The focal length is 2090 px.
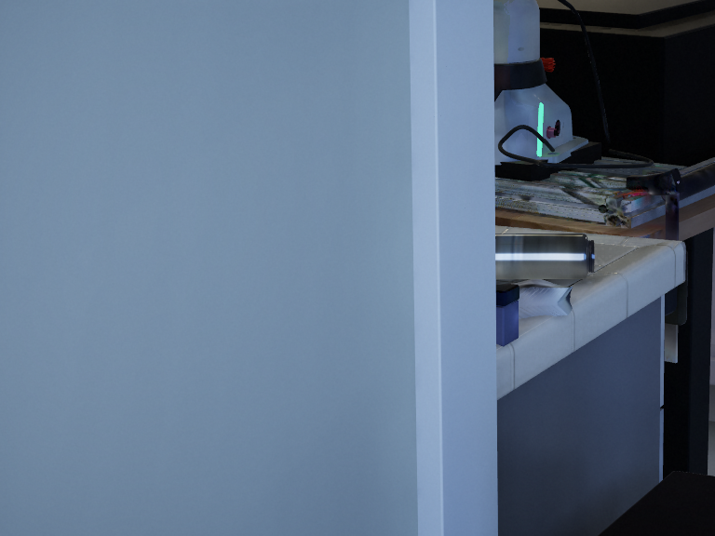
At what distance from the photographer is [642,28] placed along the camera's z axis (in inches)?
123.54

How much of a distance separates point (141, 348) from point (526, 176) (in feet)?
4.941

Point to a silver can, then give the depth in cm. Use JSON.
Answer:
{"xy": [541, 261], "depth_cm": 230.3}

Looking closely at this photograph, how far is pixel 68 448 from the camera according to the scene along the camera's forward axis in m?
1.387

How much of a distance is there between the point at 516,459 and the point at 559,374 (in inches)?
5.03

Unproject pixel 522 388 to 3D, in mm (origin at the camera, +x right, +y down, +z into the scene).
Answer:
(169, 123, 2139)

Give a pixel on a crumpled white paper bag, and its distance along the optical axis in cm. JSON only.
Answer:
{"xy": [547, 301], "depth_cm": 215.6}

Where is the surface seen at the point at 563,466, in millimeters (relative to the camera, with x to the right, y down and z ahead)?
(222, 214, 2258)

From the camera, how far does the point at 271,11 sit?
61.76 inches

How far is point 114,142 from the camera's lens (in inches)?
55.24

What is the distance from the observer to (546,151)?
296.0cm

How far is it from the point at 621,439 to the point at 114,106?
1.153 meters

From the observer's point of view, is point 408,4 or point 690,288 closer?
point 408,4

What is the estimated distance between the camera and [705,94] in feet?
10.434

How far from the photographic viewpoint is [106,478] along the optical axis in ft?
4.690

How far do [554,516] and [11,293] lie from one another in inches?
41.49

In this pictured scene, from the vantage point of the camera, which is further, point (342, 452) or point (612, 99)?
point (612, 99)

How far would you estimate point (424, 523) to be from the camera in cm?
187.2

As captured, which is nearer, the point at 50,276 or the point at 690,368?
the point at 50,276
